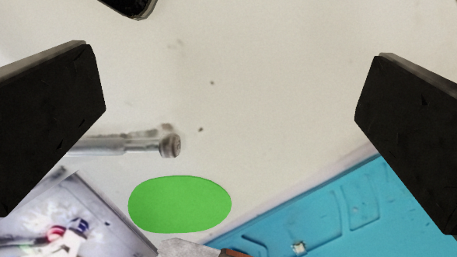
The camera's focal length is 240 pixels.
how far forward must the claw go to be level with the silver screwdriver seen at <169, 146>
A. 10.2 cm B. 3.8 cm C. 6.2 cm
B
Straight-line distance, gripper fingertips to the flat rectangular panel seen at <24, 252>?
A. 11.1 cm B. 21.8 cm
B
Is the silver screwdriver seen at <169, 146> positioned to the left or right of the gripper in this frame?
A. left B. right
A
alignment move for the green oval disc seen at <169, 199>?
A. left 4.3 cm, down 10.5 cm B. left 4.3 cm, up 10.5 cm C. right 4.3 cm, up 10.5 cm D. right 4.3 cm, down 10.5 cm
A
In the direction the gripper is pointing, how far off is the green oval disc seen at <169, 199>?
A. 17.8 cm B. 37.4 cm C. 8.5 cm D. 4.0 cm
D
in the cam frame, jaws up or down toward the silver screwdriver seen at <169, 146>
A. down B. up
A
